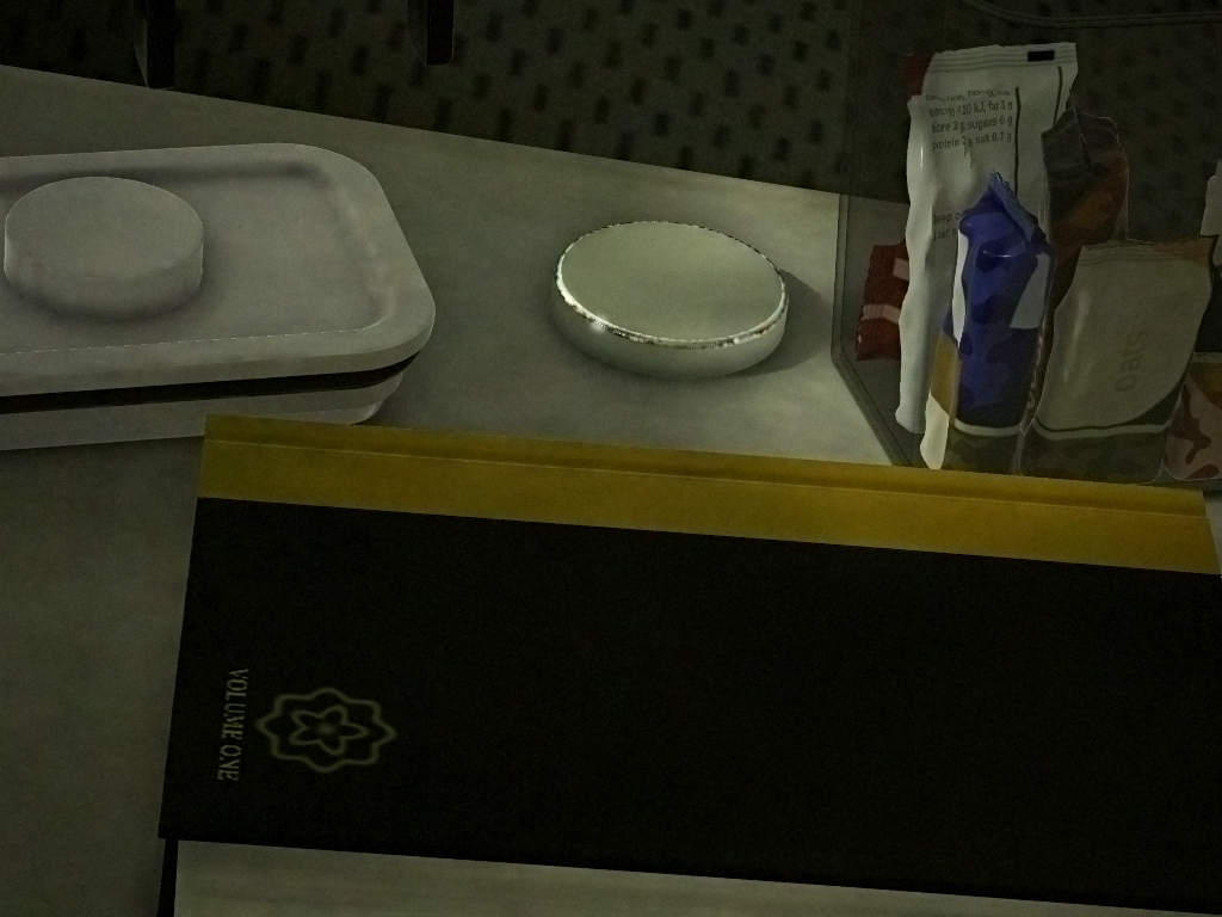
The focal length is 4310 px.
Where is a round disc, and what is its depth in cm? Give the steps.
Pixel: (630, 303)
Opposite edges: (552, 282), (786, 316)
Size in the image = sqrt((786 - 552)^2 + (316 - 282)^2) = 236 px
Actual size ≈ 6.4 cm
Depth = focal length * actual size / size in the image = 4310 * 6.4 / 236 = 116.9 cm
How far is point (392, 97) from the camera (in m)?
1.35
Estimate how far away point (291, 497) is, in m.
1.00
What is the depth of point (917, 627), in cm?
98.6
